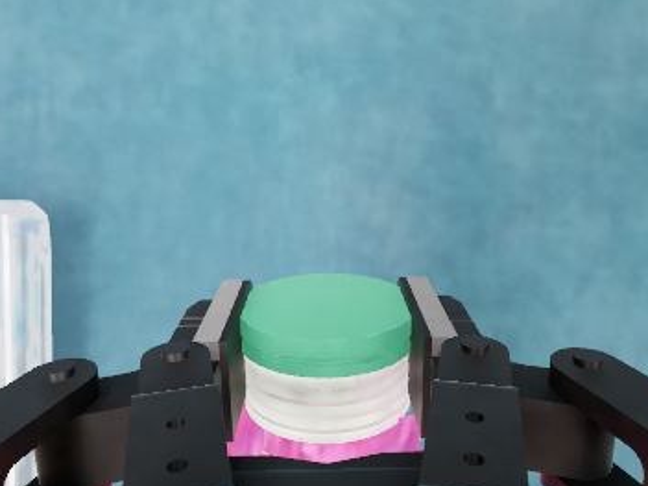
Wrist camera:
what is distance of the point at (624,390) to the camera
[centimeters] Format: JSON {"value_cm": 9.7}
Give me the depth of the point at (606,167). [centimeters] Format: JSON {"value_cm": 26.8}
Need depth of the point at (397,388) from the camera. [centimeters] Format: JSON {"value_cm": 13.6}
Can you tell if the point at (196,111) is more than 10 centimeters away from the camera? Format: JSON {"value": true}
